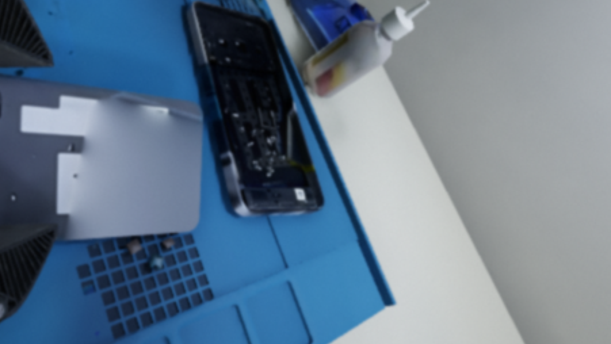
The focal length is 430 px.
I'd like to know the distance between the grey phone back cover @ (x=86, y=174) and pixel (x=283, y=94). Give it in cm. Round it. Return JSON. Answer: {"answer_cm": 19}
How far into the scene is the white bottle @ (x=354, y=57), counting from the camera, in cm? Round it. Return JSON. Answer: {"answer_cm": 35}
Need to know the nearer one: the grey phone back cover @ (x=86, y=174) or pixel (x=302, y=168). Return JSON. Answer: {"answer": "grey phone back cover @ (x=86, y=174)"}
Where along the depth axis is pixel (x=314, y=336), counting from the camera, in cm? Round it. Return JSON. Answer: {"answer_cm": 27}
